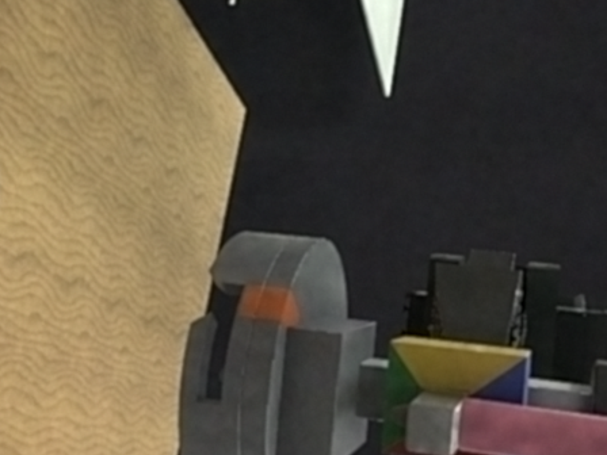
Prompt: Depth reading at pixel column 46, row 412?
(A) 27.5 centimeters
(B) 52.9 centimeters
(C) 14.3 centimeters
(D) 101.6 centimeters
Response: (B) 52.9 centimeters

Prompt: Is distance camera to pixel column 152, row 125 smaller than 110 centimeters?
(A) No
(B) Yes
Response: (B) Yes

Prompt: Not the pixel distance, the real one: how far is pixel column 94, row 290 from pixel column 92, row 164?
(A) 34.0 centimeters
(B) 7.8 centimeters
(C) 3.8 centimeters
(D) 16.3 centimeters
Response: (B) 7.8 centimeters

Prompt: What's the front-to-back distance from pixel column 237, row 282 to pixel column 57, row 25, relative to the camera?
(A) 37.0 centimeters
(B) 23.1 centimeters
Response: (B) 23.1 centimeters

Prompt: depth from camera for pixel column 134, row 35
(A) 59.0 centimeters
(B) 210.3 centimeters
(C) 111.4 centimeters
Response: (A) 59.0 centimeters

Prompt: Tell me if pixel column 94, row 290 is nearer to the camera than 40 centimeters.
(A) Yes
(B) No
Response: (B) No

Prompt: Give me the depth of pixel column 92, row 164.
(A) 55.2 centimeters
(B) 25.3 centimeters
Response: (A) 55.2 centimeters

